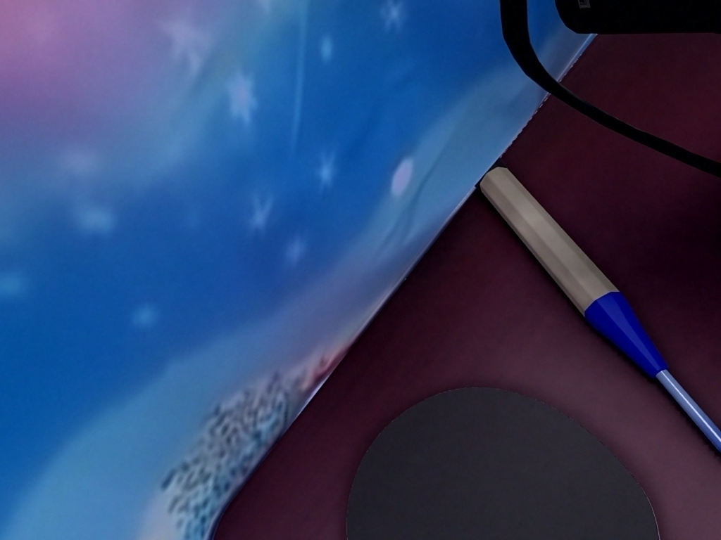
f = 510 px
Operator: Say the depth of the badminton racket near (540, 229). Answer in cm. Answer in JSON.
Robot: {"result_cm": 34.4}
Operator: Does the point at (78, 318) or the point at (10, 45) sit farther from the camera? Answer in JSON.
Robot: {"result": "point at (78, 318)"}
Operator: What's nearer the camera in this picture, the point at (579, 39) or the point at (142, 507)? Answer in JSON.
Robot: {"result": "point at (142, 507)"}
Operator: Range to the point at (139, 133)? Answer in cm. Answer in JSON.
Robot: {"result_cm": 15.9}
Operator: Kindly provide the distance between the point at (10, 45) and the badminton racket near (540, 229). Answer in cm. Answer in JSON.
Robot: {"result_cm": 30.2}
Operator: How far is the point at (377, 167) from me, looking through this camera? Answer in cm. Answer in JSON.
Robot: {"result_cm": 27.2}
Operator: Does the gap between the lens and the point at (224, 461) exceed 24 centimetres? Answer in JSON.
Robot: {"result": true}
